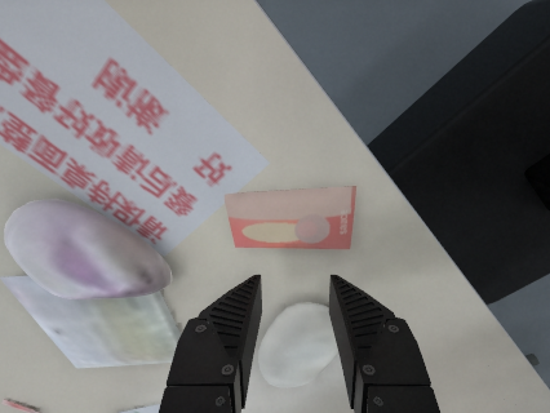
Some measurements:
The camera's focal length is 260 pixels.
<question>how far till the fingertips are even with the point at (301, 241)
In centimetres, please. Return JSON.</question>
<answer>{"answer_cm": 0.7}</answer>
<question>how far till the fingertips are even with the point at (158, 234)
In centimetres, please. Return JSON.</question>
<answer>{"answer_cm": 1.4}</answer>
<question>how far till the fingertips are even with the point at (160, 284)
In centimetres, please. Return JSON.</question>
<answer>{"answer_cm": 0.6}</answer>
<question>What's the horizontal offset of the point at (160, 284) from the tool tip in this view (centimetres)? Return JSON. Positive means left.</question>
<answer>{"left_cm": 9.0}</answer>
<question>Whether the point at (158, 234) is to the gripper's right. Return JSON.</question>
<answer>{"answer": false}</answer>
